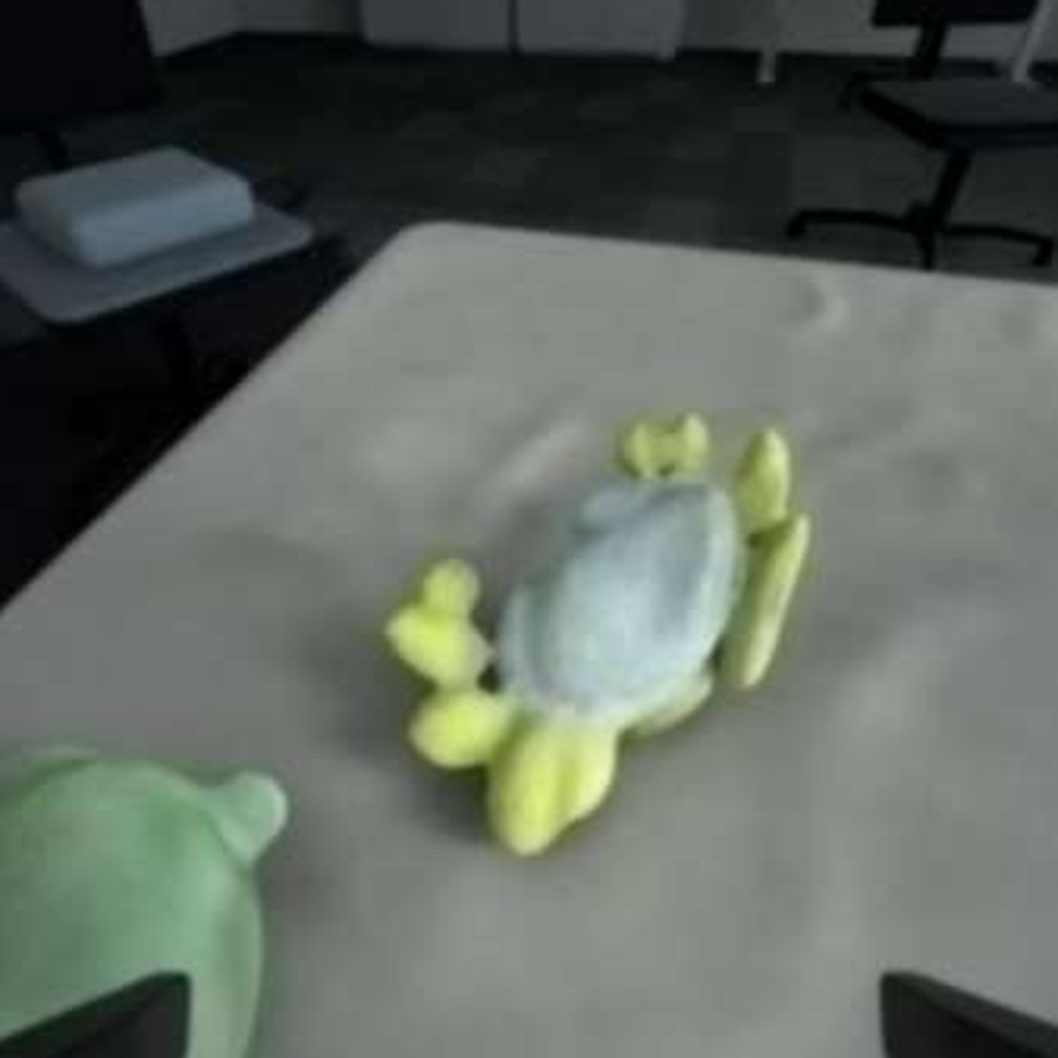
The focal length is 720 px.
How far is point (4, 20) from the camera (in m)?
1.157
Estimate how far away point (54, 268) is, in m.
1.125
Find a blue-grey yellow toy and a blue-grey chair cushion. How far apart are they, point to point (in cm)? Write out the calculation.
Blue-grey yellow toy: at (610, 616), depth ≈ 18.5 cm
Blue-grey chair cushion: at (193, 208), depth ≈ 115.3 cm
Offset across the image ≈ 72.5 cm
Depth offset = 115.3 - 18.5 = 96.8 cm
Total distance = √(offset across the image² + depth offset²) = √(72.5² + 96.8²) = 120.9 cm
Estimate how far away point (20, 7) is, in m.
1.163
